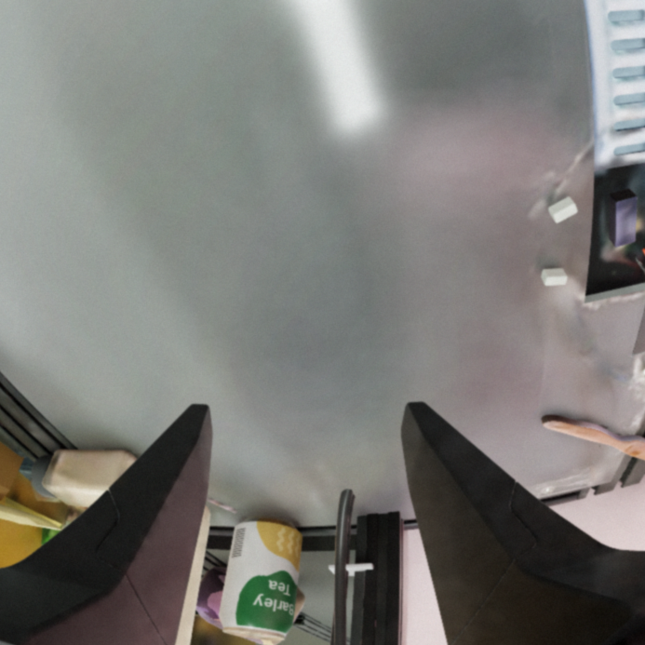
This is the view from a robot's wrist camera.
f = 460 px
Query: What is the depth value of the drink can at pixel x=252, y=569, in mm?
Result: 357
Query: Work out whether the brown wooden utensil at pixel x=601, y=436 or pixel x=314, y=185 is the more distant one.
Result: brown wooden utensil at pixel x=601, y=436
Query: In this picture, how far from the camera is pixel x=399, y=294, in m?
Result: 0.209
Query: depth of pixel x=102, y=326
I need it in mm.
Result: 235
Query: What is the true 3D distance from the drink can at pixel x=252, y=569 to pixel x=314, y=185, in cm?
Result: 33.0
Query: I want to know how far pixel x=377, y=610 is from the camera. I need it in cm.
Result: 32.4
